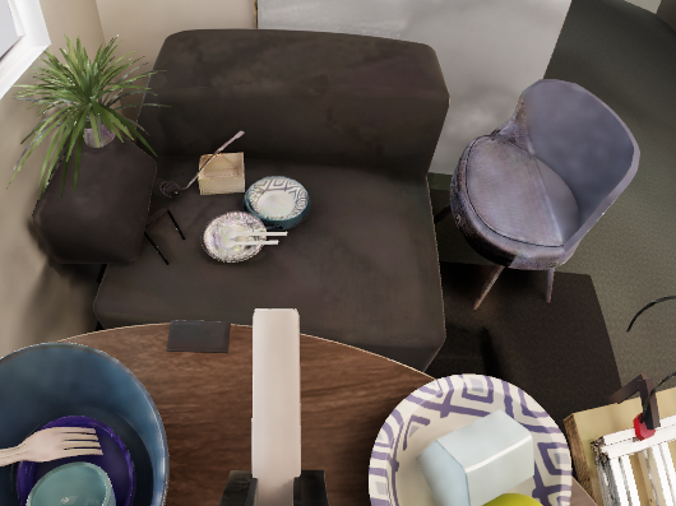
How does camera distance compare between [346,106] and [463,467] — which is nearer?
[463,467]

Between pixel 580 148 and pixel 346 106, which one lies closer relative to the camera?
pixel 346 106

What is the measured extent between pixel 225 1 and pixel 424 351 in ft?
4.28

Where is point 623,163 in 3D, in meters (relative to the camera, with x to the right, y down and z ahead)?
(0.903, -0.296, 1.246)

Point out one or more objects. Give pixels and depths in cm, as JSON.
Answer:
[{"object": "wooden fork", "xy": [49, 445], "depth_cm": 24.4}, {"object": "blue measuring scoop", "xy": [77, 492], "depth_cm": 25.1}, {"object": "green plant", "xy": [80, 92], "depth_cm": 101.5}, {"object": "chair", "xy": [580, 153], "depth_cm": 145.3}, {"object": "patterned bowl", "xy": [234, 221], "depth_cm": 127.8}, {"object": "light blue milk carton", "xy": [450, 468], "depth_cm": 24.6}]

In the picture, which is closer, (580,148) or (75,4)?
(75,4)

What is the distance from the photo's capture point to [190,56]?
130.1cm

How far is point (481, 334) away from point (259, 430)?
1.66 m

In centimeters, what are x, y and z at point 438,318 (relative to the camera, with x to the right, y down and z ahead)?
(26.3, 16.7, 117.0)

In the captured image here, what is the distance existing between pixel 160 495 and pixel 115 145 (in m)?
1.27

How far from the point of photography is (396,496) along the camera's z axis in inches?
11.00

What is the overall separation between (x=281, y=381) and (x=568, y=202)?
1616mm

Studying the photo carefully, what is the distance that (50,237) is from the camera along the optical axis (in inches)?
43.20

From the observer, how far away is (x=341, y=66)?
128.4 cm

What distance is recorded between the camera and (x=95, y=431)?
0.28m

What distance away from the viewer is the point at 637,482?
1.725 ft

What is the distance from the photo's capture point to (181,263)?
1.19 metres

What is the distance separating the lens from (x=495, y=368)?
5.075 feet
